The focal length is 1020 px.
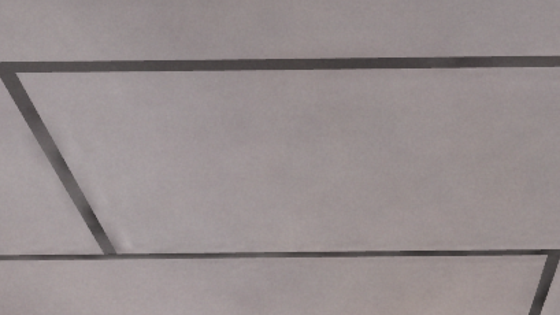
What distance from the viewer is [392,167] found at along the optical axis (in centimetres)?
9.6

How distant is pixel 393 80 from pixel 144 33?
20 mm

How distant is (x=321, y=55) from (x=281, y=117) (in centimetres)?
1.0

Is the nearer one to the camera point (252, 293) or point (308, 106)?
point (308, 106)

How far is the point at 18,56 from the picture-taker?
0.08 metres

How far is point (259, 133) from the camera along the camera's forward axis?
0.09m

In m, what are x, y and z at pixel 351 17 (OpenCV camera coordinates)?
(0.005, -0.010, 0.076)

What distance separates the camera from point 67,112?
0.09 m

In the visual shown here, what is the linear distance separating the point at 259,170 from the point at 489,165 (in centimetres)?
2.2

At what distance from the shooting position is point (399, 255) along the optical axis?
11.4 cm

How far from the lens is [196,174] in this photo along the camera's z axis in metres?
0.10

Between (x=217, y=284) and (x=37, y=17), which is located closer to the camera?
(x=37, y=17)

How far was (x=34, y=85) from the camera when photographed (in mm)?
86

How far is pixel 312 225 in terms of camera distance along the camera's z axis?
0.354 feet

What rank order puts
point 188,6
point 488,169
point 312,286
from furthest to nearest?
point 312,286 > point 488,169 > point 188,6

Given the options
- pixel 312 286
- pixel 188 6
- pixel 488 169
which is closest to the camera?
pixel 188 6

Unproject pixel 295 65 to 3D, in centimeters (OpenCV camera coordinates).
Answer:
(0.1, -0.7, 8.2)

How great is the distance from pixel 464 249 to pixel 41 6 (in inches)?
2.22

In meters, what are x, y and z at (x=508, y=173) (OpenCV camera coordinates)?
(0.022, 0.002, 0.096)

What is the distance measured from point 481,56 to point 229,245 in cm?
4.4

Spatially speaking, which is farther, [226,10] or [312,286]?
[312,286]

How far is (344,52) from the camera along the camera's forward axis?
8.0 centimetres
